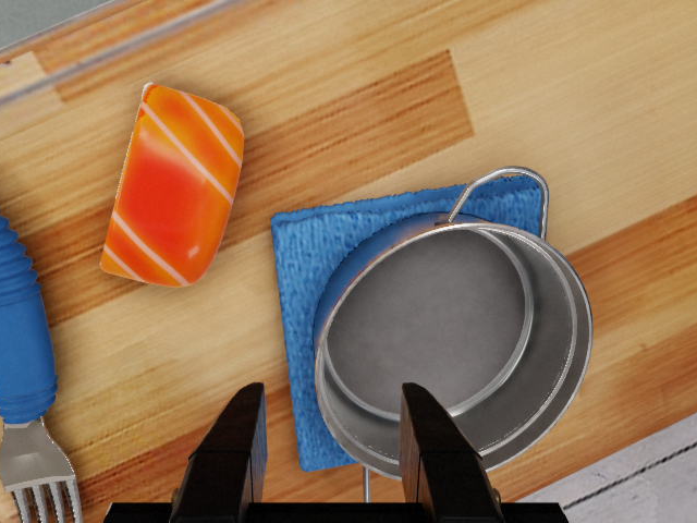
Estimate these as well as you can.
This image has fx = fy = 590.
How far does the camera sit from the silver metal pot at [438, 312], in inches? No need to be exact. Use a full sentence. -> The camera is separated from the silver metal pot at [438, 312] by 9in.
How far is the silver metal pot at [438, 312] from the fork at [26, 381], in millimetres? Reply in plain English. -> Straight-line distance, the silver metal pot at [438, 312] to the fork at [26, 381]: 148mm.
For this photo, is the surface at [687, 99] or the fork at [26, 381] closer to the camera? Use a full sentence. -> Of the surface at [687, 99] and the fork at [26, 381], nearest the camera position is the fork at [26, 381].
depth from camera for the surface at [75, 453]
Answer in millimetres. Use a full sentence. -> The range from the camera to the surface at [75, 453] is 222mm.
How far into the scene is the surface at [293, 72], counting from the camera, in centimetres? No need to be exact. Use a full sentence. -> From the viewpoint of this photo, the surface at [293, 72] is 19cm away.
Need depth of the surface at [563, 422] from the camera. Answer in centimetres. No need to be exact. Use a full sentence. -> The surface at [563, 422] has a depth from the camera of 28cm.
